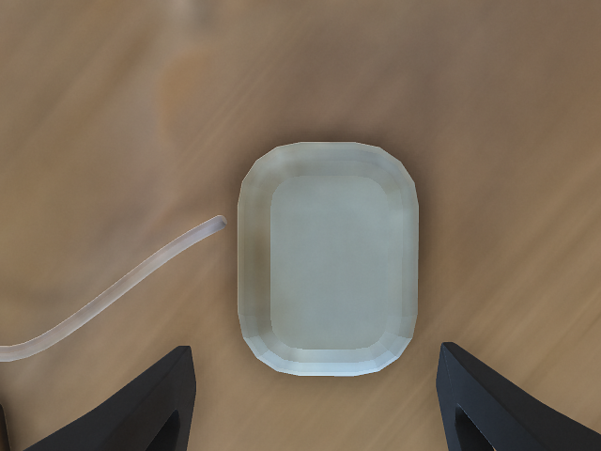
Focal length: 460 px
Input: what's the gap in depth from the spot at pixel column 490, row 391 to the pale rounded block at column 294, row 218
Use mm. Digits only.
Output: 25
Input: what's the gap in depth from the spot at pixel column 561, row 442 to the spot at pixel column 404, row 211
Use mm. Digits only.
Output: 42
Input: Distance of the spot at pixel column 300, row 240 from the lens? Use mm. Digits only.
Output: 107
